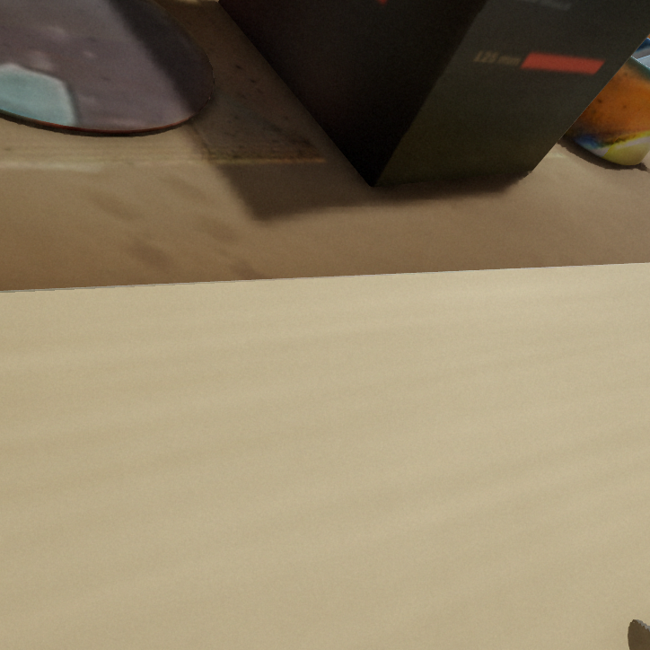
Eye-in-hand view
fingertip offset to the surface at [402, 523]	right 1.8 centimetres, up 0.5 centimetres and forward 2.5 centimetres
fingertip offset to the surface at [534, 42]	right 8.1 centimetres, up 13.5 centimetres and forward 16.3 centimetres
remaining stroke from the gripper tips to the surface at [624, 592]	3.5 centimetres
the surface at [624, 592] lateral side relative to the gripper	right
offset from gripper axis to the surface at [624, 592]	right 6.2 centimetres and down 1.2 centimetres
